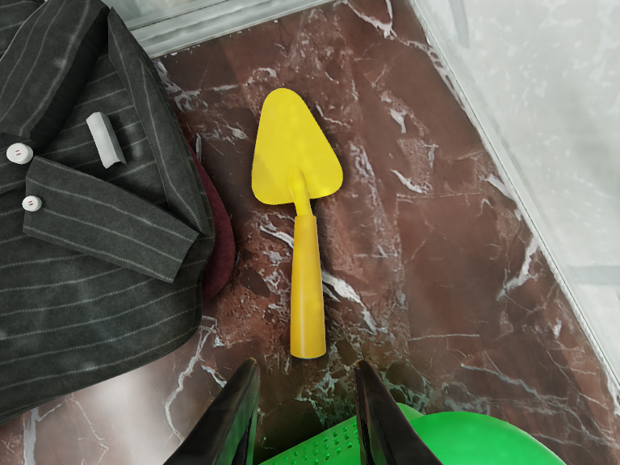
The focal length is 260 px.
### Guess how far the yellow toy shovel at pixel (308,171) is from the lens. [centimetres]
20.8 centimetres

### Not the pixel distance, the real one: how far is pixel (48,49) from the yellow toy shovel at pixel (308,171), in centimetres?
17.0 centimetres

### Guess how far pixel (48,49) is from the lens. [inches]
5.8 inches

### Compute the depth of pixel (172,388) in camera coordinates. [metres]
0.188 metres

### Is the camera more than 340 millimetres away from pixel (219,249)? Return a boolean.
False

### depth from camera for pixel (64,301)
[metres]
0.139 metres

